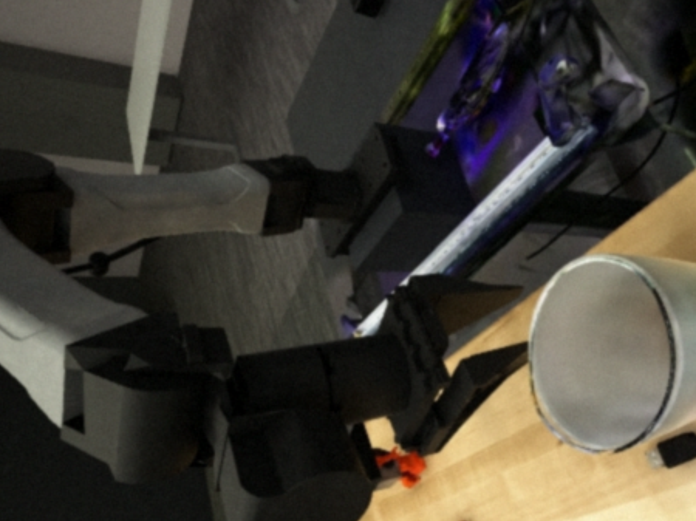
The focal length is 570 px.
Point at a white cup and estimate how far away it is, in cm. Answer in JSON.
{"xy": [608, 336], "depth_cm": 35.7}
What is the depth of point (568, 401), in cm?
32.4
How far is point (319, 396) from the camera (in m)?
0.349
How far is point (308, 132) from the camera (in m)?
1.234
